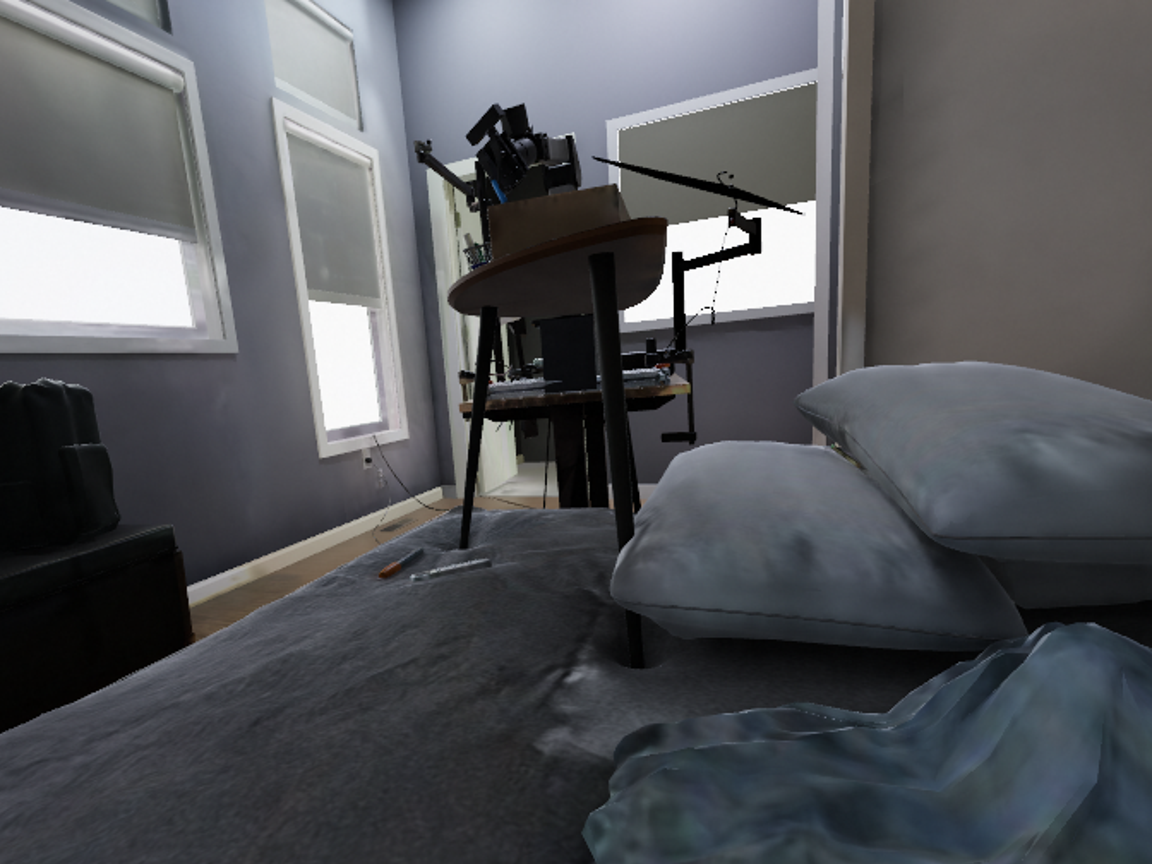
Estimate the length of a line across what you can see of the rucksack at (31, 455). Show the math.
Actual size: about 46.1 cm
Opposite edges: (15, 382), (51, 546)
Size in pixels = sqrt((51 - 15)^2 + (546 - 382)^2) = 168 px
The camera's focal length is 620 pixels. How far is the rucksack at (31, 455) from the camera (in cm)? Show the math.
Distance from the camera = focal length * actual size / size in pixels = 620 * 46.1 / 168 = 170.1 cm
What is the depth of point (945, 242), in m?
2.008
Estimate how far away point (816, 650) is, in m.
0.672
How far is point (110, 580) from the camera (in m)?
1.758
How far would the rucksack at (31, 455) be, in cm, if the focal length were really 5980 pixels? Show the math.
Distance from the camera = focal length * actual size / size in pixels = 5980 * 46.1 / 168 = 1640.9 cm
